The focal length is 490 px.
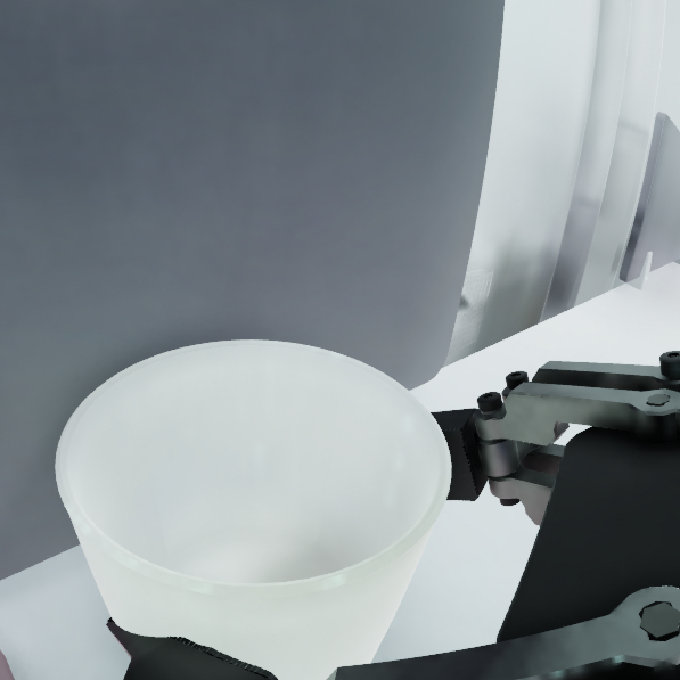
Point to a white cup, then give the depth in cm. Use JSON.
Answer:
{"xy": [199, 524], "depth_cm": 14.8}

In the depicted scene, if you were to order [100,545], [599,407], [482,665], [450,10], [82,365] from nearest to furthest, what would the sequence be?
[482,665] < [100,545] < [599,407] < [82,365] < [450,10]

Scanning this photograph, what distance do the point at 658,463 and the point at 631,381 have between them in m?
0.03

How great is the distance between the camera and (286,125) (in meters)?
0.14

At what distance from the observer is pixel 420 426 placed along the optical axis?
0.357 ft

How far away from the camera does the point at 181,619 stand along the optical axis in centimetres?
6.5

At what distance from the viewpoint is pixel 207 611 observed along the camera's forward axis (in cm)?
6.3

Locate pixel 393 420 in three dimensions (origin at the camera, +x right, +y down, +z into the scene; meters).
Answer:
(0.013, 0.020, 0.120)

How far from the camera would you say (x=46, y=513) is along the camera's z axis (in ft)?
0.41

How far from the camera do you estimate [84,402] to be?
0.318 ft

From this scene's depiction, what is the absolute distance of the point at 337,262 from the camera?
0.582 feet

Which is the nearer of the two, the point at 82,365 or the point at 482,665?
the point at 482,665

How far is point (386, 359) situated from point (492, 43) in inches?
6.23

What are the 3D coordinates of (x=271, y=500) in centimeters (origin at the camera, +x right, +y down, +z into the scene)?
(-2.2, 5.2, 15.3)

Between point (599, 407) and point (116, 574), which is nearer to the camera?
point (116, 574)

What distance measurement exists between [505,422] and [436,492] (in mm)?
34

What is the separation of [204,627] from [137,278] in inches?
3.59

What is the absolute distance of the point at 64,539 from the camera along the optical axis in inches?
5.19
